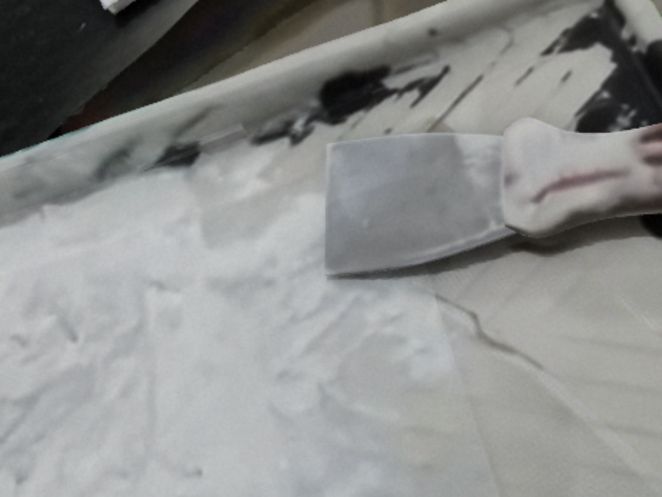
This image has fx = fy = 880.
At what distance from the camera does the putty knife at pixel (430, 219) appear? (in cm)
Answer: 35.3 cm
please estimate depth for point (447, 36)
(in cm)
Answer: 39.0 cm
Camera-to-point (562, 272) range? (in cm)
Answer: 33.9 cm
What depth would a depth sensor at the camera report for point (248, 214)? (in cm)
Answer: 38.5 cm
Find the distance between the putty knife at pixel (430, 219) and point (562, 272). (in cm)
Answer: 5.3 cm
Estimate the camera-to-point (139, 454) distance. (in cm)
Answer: 34.3 cm
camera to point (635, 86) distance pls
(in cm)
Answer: 36.3 cm
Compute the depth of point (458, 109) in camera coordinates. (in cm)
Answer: 38.2 cm
